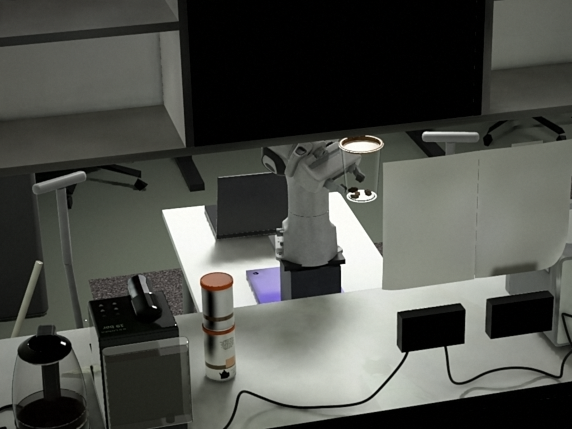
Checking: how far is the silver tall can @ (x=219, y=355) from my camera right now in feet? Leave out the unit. 10.6
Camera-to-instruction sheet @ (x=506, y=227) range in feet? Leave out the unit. 9.9
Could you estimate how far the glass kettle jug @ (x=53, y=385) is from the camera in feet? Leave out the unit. 9.6
